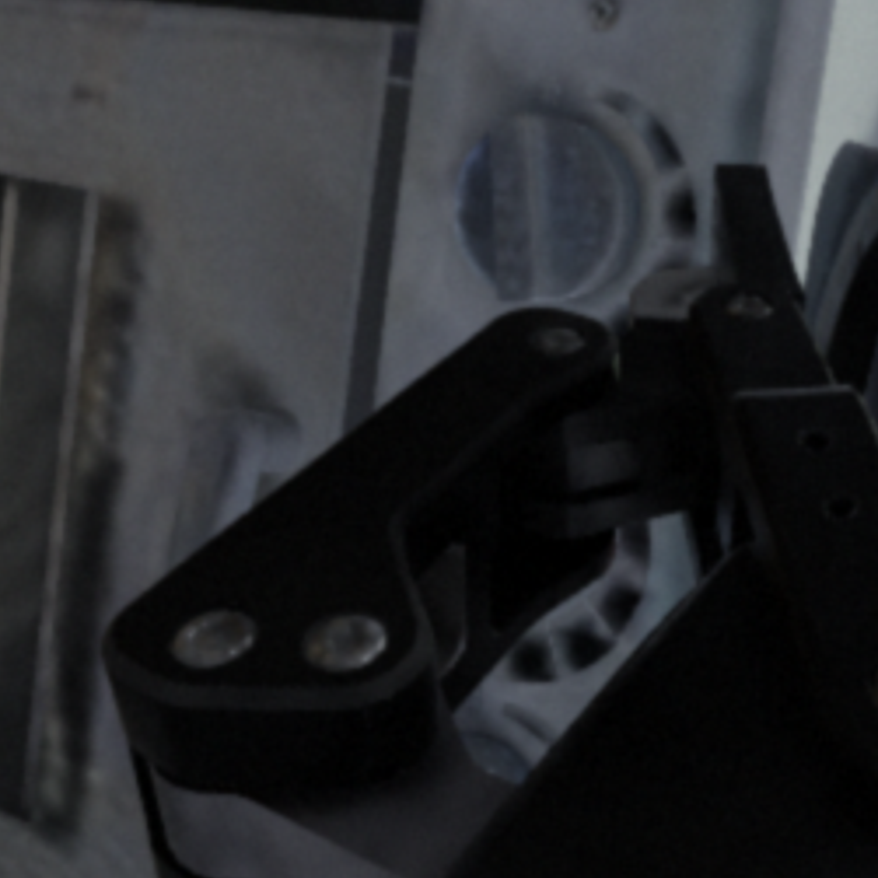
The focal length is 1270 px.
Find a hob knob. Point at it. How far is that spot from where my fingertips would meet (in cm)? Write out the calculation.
Where the fingertips would meet: pixel (843, 231), depth ≈ 17.4 cm
Hob knob: pixel (564, 187), depth ≈ 26.6 cm
Ahead = object depth − fingertip depth = 26.6 − 17.4 = 9.2 cm
Right of the fingertips ≈ -4.1 cm
Down from the fingertips ≈ -1.6 cm
Straight-line distance = √(ahead² + right² + down²) = √(9.2² + (-4.1)² + (-1.6)²) = 10.2 cm
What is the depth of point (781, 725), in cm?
8.1
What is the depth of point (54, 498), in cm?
36.3
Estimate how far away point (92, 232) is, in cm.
35.4
